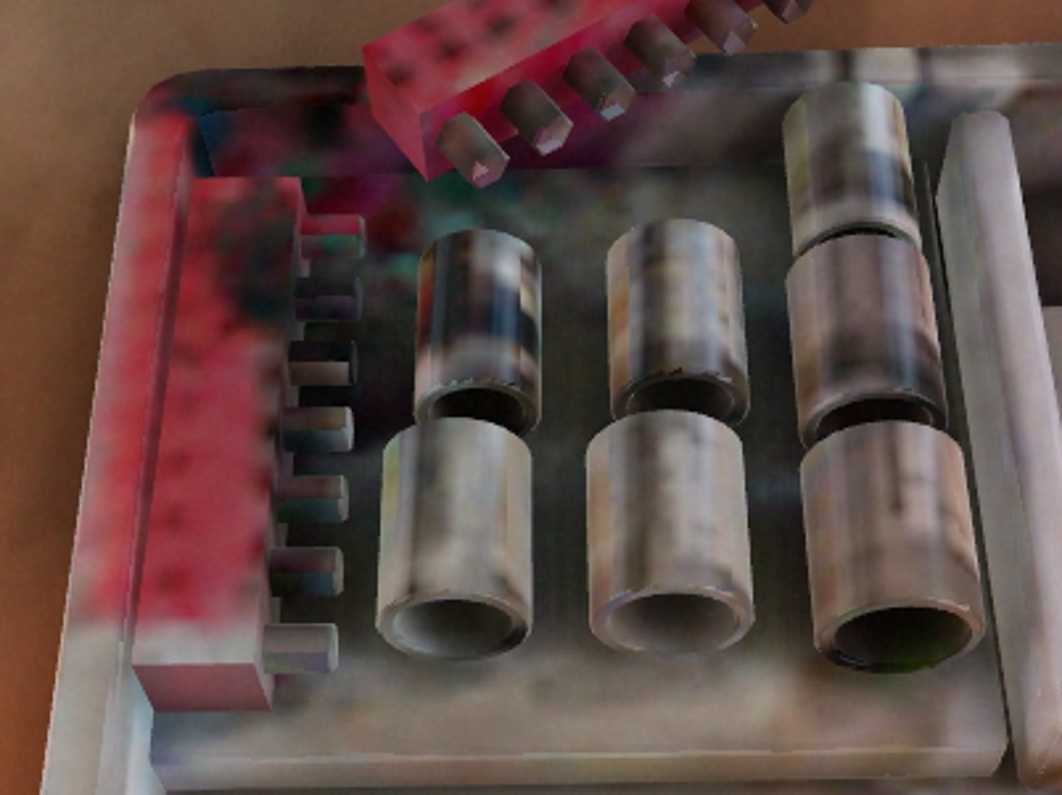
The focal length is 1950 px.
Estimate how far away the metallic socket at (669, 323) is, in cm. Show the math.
Real span ≈ 1.6 cm
Edge pixels: (607, 323), (744, 323)
Span in the image = 744 − 607 = 137 px
Distance from the camera = focal length × real span ÷ span in the image = 1950 × 1.6 ÷ 137 = 22.8 cm
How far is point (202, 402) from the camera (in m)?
0.22
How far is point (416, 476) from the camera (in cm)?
21.1
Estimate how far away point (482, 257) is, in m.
0.23
